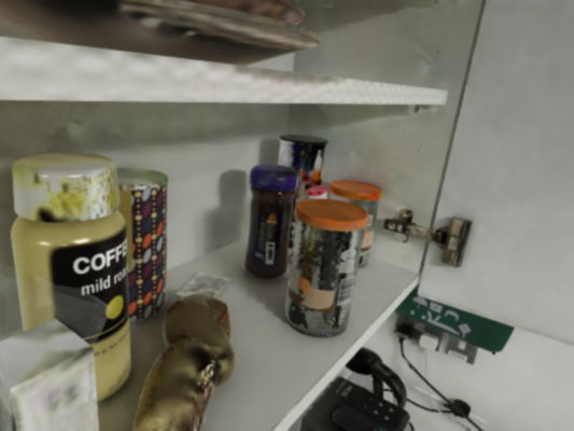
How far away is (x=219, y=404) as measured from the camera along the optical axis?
324mm

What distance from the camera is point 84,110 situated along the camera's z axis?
381 millimetres

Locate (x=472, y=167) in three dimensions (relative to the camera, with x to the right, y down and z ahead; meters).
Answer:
(0.241, -0.063, 0.535)

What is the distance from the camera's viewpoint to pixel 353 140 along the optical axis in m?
0.62

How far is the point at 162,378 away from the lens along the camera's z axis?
0.29 metres

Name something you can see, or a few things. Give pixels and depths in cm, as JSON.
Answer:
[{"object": "small white container", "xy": [25, 363], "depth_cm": 17.0}, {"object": "small dark jar", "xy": [260, 250], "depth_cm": 52.2}]

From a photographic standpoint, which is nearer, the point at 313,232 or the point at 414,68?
the point at 313,232

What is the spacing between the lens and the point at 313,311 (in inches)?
16.35

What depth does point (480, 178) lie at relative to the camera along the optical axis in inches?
21.00

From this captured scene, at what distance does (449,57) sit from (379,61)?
9.3 cm

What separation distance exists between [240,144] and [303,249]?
0.25m

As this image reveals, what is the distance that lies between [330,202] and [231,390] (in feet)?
0.71

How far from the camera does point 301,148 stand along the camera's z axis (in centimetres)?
56.4

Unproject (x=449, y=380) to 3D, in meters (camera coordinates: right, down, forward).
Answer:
(0.512, 0.523, 1.291)

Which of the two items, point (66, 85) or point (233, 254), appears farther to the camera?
point (233, 254)

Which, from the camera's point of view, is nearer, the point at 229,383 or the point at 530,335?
the point at 229,383

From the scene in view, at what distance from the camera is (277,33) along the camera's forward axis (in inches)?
8.16

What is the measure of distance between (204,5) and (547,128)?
1.531 feet
